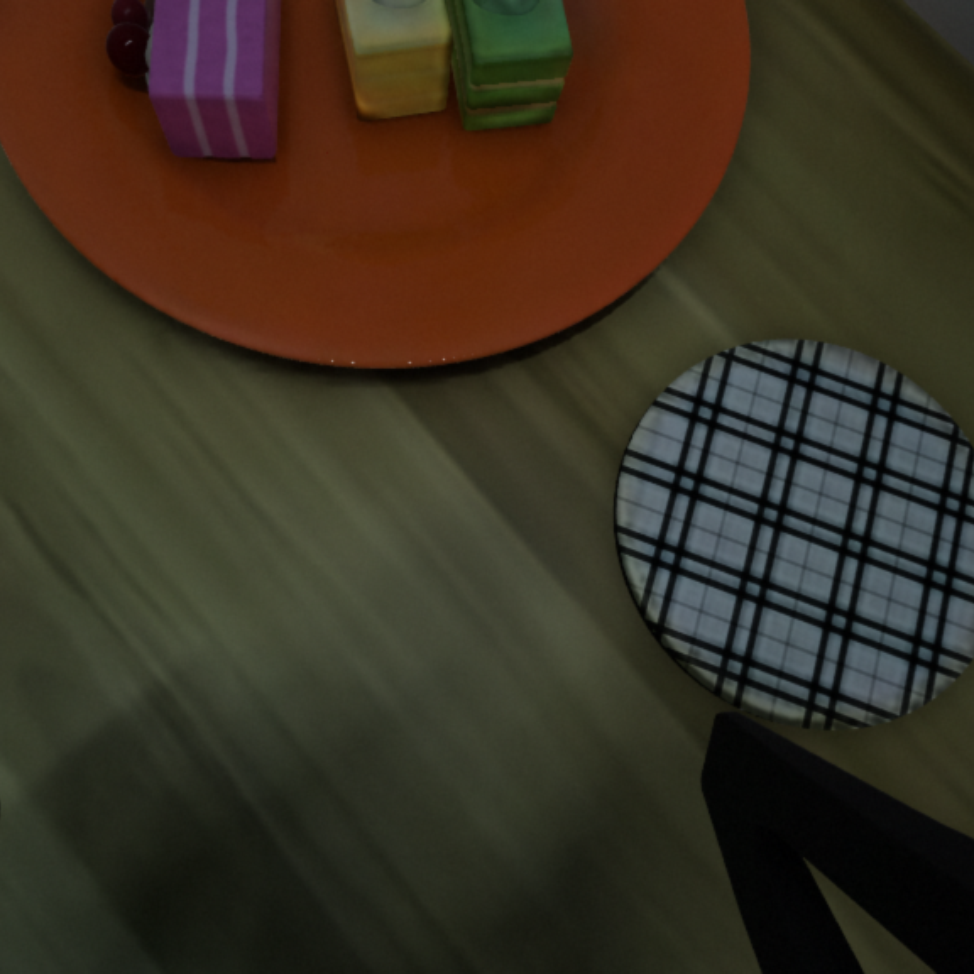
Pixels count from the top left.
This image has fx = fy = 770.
[INFO] the plaid round coaster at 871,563 side relative to gripper (left/right): right
[INFO] lens-to-plaid round coaster distance: 212 millimetres
[INFO] TCP advance needed to reach point 575,156: 163 millimetres
[INFO] point 291,0 camera depth: 240 millimetres
[INFO] side offset from the gripper to point 291,0: 17 millimetres left
[INFO] distance from fingertips to point 849,516: 169 millimetres
[INFO] TCP correction for point 575,156: 66 millimetres right and 71 millimetres up
